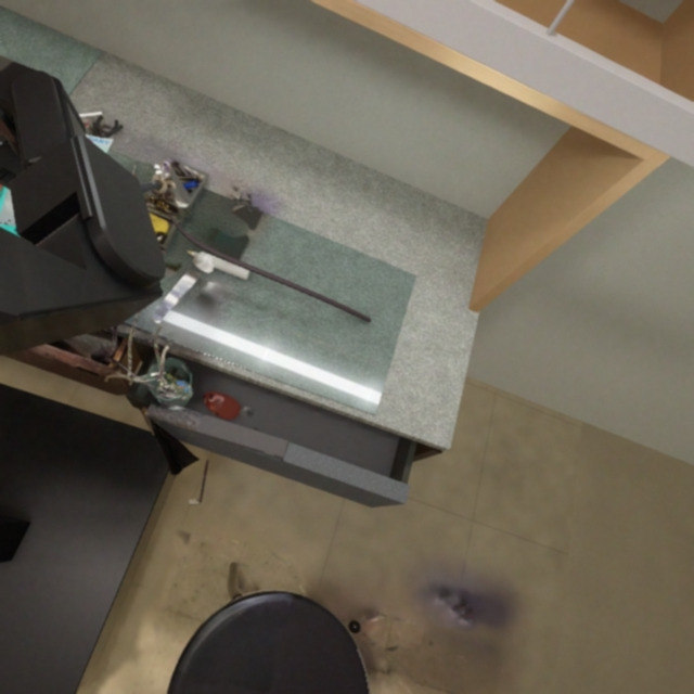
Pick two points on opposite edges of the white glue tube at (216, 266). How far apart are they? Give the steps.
Actual size ~ 9.4 cm
Edges: (194, 258), (247, 279)
Size in the image = sqrt((247 - 194)**2 + (279 - 258)**2) = 57 px
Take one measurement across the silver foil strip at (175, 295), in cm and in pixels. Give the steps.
Actual size ~ 10.7 cm
Edges: (154, 321), (195, 272)
Size in the image = sqrt((195 - 154)**2 + (321 - 272)**2) = 64 px
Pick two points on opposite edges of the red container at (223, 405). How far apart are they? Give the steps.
Actual size ~ 7.2 cm
Edges: (202, 395), (238, 413)
Size in the image = sqrt((238 - 202)**2 + (413 - 395)**2) = 40 px
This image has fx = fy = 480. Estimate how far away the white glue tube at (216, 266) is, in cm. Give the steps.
Distance = focal length * actual size / size in the image = 480 * 9.4 / 57 = 79.2 cm
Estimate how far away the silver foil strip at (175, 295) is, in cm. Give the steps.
Distance = focal length * actual size / size in the image = 480 * 10.7 / 64 = 80.2 cm
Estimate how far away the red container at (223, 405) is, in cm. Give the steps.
Distance = focal length * actual size / size in the image = 480 * 7.2 / 40 = 86.4 cm
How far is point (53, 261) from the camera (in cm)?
36.7
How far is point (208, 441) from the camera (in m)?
0.858
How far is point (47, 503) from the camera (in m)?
1.086
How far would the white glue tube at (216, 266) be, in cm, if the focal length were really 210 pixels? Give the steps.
Distance = focal length * actual size / size in the image = 210 * 9.4 / 57 = 34.6 cm
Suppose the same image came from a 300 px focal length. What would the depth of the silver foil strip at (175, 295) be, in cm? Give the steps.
Distance = focal length * actual size / size in the image = 300 * 10.7 / 64 = 50.2 cm
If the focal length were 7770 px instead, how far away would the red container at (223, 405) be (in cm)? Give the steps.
Distance = focal length * actual size / size in the image = 7770 * 7.2 / 40 = 1398.6 cm
